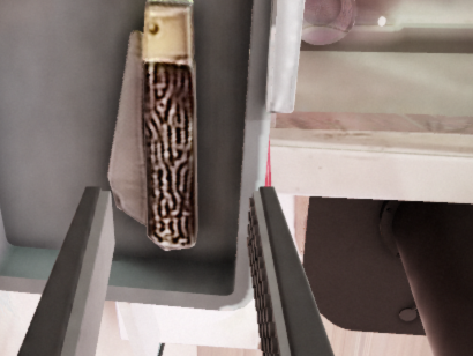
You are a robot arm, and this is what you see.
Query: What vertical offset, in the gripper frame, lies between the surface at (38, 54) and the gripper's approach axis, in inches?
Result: up: 1.2 inches
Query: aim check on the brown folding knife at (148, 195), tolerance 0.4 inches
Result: no
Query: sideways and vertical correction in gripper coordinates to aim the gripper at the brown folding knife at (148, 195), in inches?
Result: left: 0.5 inches, then down: 0.8 inches
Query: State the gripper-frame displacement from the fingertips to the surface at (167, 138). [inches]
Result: left: 0.2 inches, then up: 0.2 inches, then forward: 1.5 inches
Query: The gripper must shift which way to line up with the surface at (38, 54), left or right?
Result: left
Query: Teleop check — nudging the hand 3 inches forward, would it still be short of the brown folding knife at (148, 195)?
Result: no
